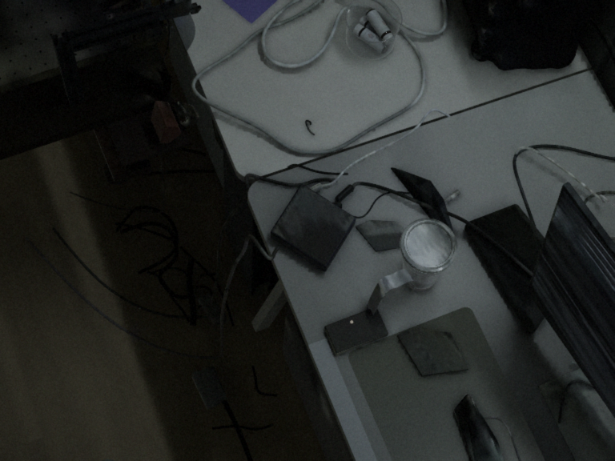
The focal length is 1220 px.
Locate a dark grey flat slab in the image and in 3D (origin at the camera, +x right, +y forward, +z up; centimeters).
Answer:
(444, 351), at (24.6, 219.2, -21.8)

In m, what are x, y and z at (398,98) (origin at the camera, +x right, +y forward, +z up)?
(0.179, 2.409, 0.260)

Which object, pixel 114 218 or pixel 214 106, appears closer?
pixel 214 106

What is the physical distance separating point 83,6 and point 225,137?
0.39 m

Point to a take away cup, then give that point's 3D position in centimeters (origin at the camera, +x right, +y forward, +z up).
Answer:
[439, 250], at (23.0, 213.3, -3.4)

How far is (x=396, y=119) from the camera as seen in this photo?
2.39m

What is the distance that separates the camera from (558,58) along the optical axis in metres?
2.42

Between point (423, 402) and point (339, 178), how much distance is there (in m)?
0.46

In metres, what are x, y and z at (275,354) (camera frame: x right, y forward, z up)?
(-0.078, 2.936, -0.299)

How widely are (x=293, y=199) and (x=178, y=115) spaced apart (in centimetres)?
29.4

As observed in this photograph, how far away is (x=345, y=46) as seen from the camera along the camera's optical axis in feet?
8.04

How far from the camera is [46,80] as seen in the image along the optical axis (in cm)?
237.8

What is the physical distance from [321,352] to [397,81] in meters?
0.59

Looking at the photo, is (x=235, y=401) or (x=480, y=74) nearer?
(x=480, y=74)

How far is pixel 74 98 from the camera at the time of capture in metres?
2.36

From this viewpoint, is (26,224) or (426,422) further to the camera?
(26,224)

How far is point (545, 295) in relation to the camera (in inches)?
82.45

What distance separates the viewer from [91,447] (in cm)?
282.5

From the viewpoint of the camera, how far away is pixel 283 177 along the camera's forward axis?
2.33 m
